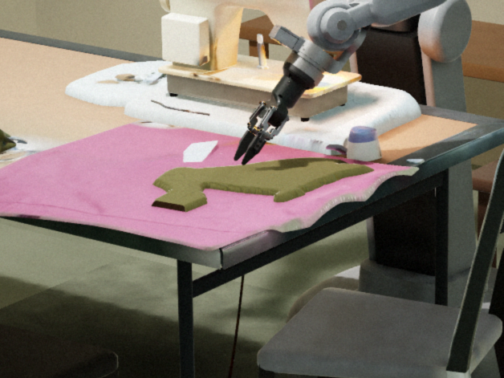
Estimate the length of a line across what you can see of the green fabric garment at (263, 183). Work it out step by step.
Physical span ~ 35.0 cm
Edges: (165, 191), (353, 176)
Span in the image = sqrt((353 - 165)**2 + (191 - 176)**2) = 189 px
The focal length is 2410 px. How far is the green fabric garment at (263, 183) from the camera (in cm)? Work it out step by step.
Distance from the camera = focal length * physical span / span in the image = 2410 * 35.0 / 189 = 446.3 cm
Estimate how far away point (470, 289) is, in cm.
428.4
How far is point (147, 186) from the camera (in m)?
4.324
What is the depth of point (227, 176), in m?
4.331
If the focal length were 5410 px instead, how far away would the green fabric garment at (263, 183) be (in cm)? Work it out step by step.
Distance from the camera = focal length * physical span / span in the image = 5410 * 35.0 / 189 = 1001.9 cm
